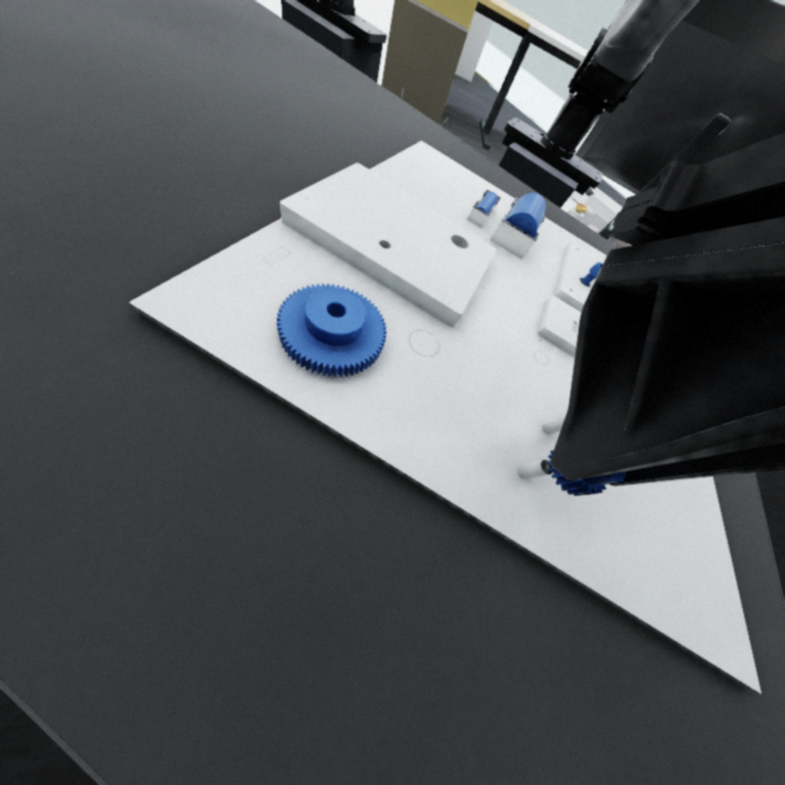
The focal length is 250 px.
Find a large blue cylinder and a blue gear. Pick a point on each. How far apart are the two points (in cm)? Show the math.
Large blue cylinder: pixel (533, 212), depth ~ 23.7 cm
Blue gear: pixel (337, 339), depth ~ 13.5 cm
Gap across the image ~ 21.6 cm
Depth gap = 23.7 - 13.5 = 10.2 cm
Total distance = sqrt(gap across the image**2 + depth gap**2) = sqrt(21.6**2 + 10.2**2) = 23.9 cm
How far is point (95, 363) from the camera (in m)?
0.121
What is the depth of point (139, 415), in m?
0.116
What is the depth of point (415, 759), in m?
0.092
